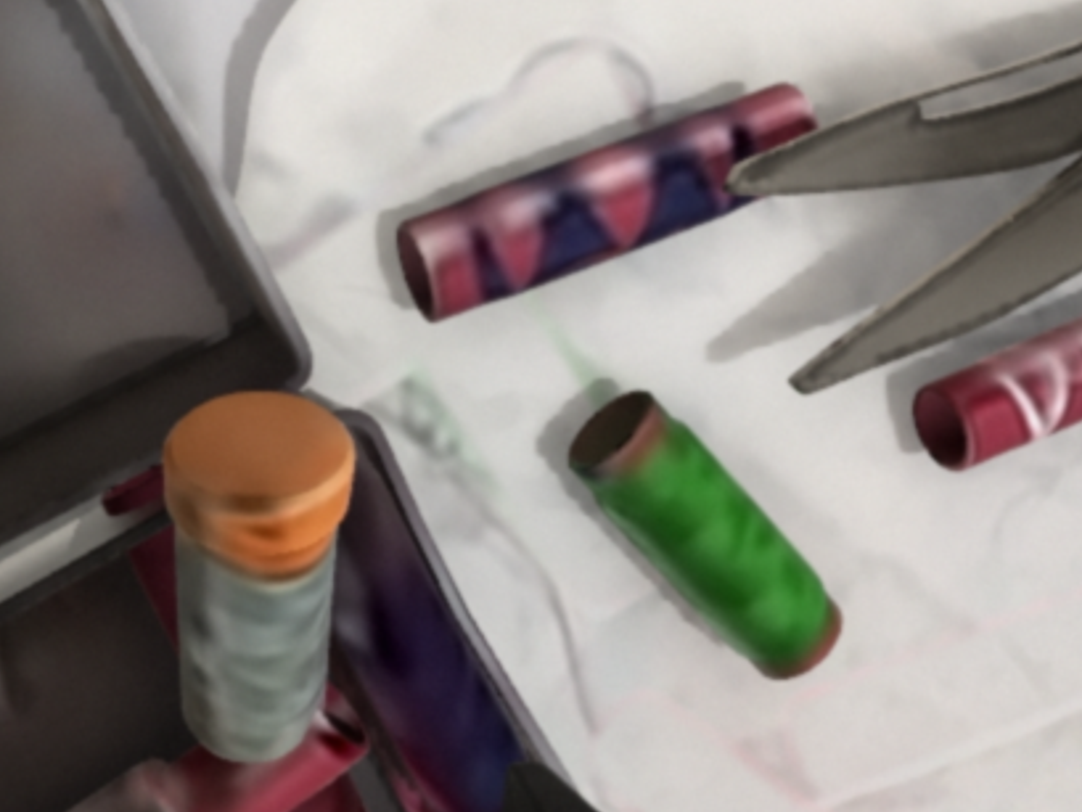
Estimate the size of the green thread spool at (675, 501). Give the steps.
Actual size: about 4.9 cm
Endpoints: (595, 415), (822, 659)
Size in the image = sqrt((822 - 595)^2 + (659 - 415)^2) = 333 px
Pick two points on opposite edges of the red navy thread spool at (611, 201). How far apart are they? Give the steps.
Actual size: about 1.5 cm
Endpoints: (592, 150), (630, 250)
Size in the image = sqrt((630 - 592)^2 + (250 - 150)^2) = 107 px
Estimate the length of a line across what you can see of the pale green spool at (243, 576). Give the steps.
Actual size: about 1.7 cm
Endpoints: (177, 576), (333, 576)
Size in the image = 333 - 177 = 156 px
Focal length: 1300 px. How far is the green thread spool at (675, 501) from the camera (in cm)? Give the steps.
Depth = focal length * actual size / size in the image = 1300 * 4.9 / 333 = 19.1 cm
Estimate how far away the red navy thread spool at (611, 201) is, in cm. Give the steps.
Depth = focal length * actual size / size in the image = 1300 * 1.5 / 107 = 18.2 cm
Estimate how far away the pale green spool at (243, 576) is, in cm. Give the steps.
Depth = focal length * actual size / size in the image = 1300 * 1.7 / 156 = 14.2 cm
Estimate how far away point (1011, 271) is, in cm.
18.1
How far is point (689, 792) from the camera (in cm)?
21.1
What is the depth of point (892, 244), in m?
0.198
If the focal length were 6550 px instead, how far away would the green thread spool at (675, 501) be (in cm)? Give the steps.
Depth = focal length * actual size / size in the image = 6550 * 4.9 / 333 = 96.4 cm
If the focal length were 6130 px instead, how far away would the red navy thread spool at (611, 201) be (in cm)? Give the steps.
Depth = focal length * actual size / size in the image = 6130 * 1.5 / 107 = 85.9 cm
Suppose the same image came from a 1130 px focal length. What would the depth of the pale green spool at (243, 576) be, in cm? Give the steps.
Depth = focal length * actual size / size in the image = 1130 * 1.7 / 156 = 12.3 cm
